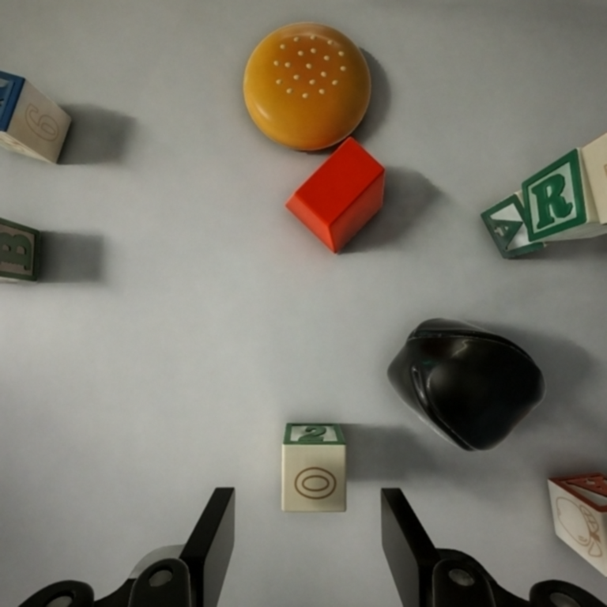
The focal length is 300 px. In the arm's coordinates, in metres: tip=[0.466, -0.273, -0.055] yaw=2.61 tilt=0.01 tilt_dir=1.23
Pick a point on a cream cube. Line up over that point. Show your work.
Cream cube: at (307, 455)
Where the gripper would land: (306, 478)
Offset right in the picture: about 0.000 m
Offset up in the picture: about 0.010 m
Picture right, in the arm's axes = (cos(yaw), sin(yaw)) = (cos(2.61), sin(2.61)) = (-0.862, 0.507)
Picture up, in the arm's axes = (-sin(yaw), cos(yaw)) = (-0.507, -0.862)
Move = offset right * picture right + offset up * picture up = 0.000 * (-0.862, 0.507) + 0.010 * (-0.507, -0.862) = (-0.005, -0.009) m
New position = tip + move = (0.466, -0.273) + (-0.005, -0.009) = (0.461, -0.282) m
Distance to move = sqrt((-0.005)^2 + (-0.009)^2) = 0.010 m
Already lined up (within 0.02 m)? 0.010 < 0.02, so yes
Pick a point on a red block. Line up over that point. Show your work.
Red block: at (345, 202)
Where the gripper would land: (306, 478)
Offset right in the picture: about 0.018 m
Offset up in the picture: about 0.127 m
Picture right, in the arm's axes = (cos(yaw), sin(yaw)) = (cos(2.61), sin(2.61)) = (-0.862, 0.507)
Picture up, in the arm's axes = (-sin(yaw), cos(yaw)) = (-0.507, -0.862)
Move = offset right * picture right + offset up * picture up = 0.018 * (-0.862, 0.507) + 0.127 * (-0.507, -0.862) = (-0.080, -0.100) m
New position = tip + move = (0.466, -0.273) + (-0.080, -0.100) = (0.386, -0.373) m
Distance to move = sqrt((-0.080)^2 + (-0.100)^2) = 0.128 m
Already lined up (within 0.02 m)? 0.128 >= 0.02, so no
